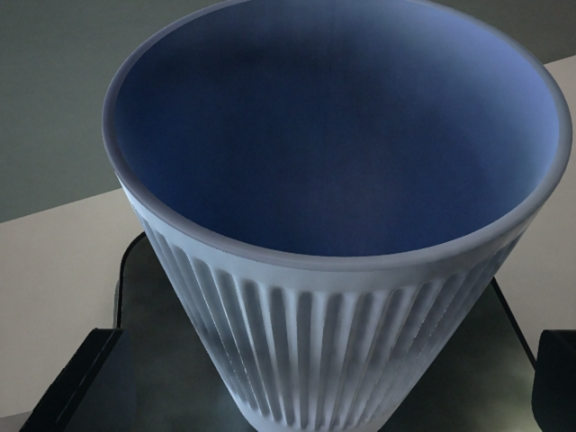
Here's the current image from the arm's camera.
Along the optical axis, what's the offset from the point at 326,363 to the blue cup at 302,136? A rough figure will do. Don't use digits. Five centimetres.
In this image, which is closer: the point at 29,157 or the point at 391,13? The point at 391,13.
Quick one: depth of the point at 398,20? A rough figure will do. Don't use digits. Thirteen centimetres.
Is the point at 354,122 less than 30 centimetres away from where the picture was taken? Yep.
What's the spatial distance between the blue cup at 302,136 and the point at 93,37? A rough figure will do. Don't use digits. One hundred ninety-two centimetres.
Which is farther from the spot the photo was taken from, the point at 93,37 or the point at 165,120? The point at 93,37.
